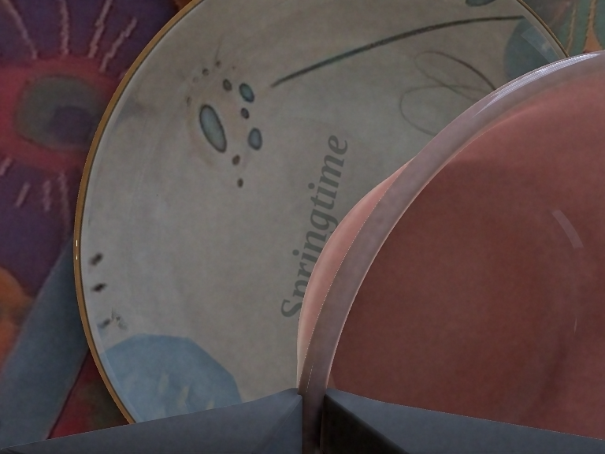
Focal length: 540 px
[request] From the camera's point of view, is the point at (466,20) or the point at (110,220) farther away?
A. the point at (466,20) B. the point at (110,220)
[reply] A. the point at (466,20)
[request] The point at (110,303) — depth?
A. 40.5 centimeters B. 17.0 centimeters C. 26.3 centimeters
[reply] B. 17.0 centimeters
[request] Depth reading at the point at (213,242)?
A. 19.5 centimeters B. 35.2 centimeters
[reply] A. 19.5 centimeters
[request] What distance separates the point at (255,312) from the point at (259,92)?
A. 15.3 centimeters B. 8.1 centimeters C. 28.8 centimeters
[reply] B. 8.1 centimeters
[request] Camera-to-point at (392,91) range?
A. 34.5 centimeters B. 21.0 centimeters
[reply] B. 21.0 centimeters
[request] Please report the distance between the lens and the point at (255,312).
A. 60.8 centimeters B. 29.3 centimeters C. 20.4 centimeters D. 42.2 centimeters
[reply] C. 20.4 centimeters
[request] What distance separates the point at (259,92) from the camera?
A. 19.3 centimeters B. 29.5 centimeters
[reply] A. 19.3 centimeters
